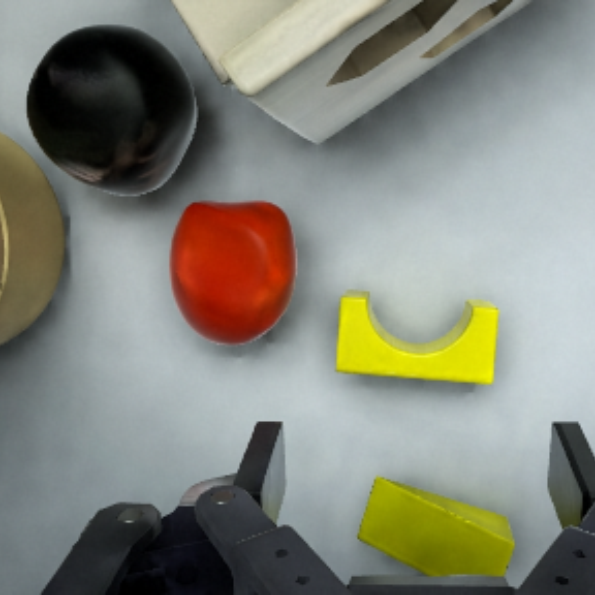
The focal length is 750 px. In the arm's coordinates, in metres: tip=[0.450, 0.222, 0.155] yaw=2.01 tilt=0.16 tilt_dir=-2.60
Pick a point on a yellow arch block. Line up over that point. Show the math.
Yellow arch block: pixel (422, 360)
Where the gripper would land: (412, 368)
Error right in the image ≈ 0.004 m
Error up in the image ≈ 0.008 m
Image right, in the arm's axes = (cos(yaw), sin(yaw)) = (cos(2.01), sin(2.01)) = (-0.425, 0.905)
Image up, in the arm's axes = (-sin(yaw), cos(yaw)) = (-0.905, -0.425)
Move = error right × image right + error up × image up = 0.004 × (-0.425, 0.905) + 0.008 × (-0.905, -0.425) = (-0.009, 0.000) m
New position = tip + move = (0.450, 0.222) + (-0.009, 0.000) = (0.441, 0.222) m
Distance to move = √((-0.009)² + 0.000²) = 0.009 m
Lined up already (within 0.02 m)? 0.009 < 0.02, so yes
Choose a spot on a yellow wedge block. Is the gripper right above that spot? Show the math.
Yellow wedge block: pixel (443, 538)
Where the gripper would land: (412, 368)
Error right in the image ≈ 0.012 m
Error up in the image ≈ -0.070 m
Image right, in the arm's axes = (cos(yaw), sin(yaw)) = (cos(2.01), sin(2.01)) = (-0.425, 0.905)
Image up, in the arm's axes = (-sin(yaw), cos(yaw)) = (-0.905, -0.425)
Move = error right × image right + error up × image up = 0.012 × (-0.425, 0.905) + (-0.070) × (-0.905, -0.425) = (0.058, 0.041) m
New position = tip + move = (0.450, 0.222) + (0.058, 0.041) = (0.508, 0.263) m
Distance to move = √(0.058² + 0.041²) = 0.071 m
Lined up (within 0.02 m)? 0.071 ≥ 0.02, so no
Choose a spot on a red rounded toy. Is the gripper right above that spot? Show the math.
Red rounded toy: pixel (234, 304)
Where the gripper would land: (412, 368)
Error right in the image ≈ -0.064 m
Error up in the image ≈ 0.031 m
Image right, in the arm's axes = (cos(yaw), sin(yaw)) = (cos(2.01), sin(2.01)) = (-0.425, 0.905)
Image up, in the arm's axes = (-sin(yaw), cos(yaw)) = (-0.905, -0.425)
Move = error right × image right + error up × image up = -0.064 × (-0.425, 0.905) + 0.031 × (-0.905, -0.425) = (-0.001, -0.071) m
New position = tip + move = (0.450, 0.222) + (-0.001, -0.071) = (0.449, 0.151) m
Distance to move = √((-0.001)² + (-0.071)²) = 0.071 m
Lined up (within 0.02 m)? 0.071 ≥ 0.02, so no
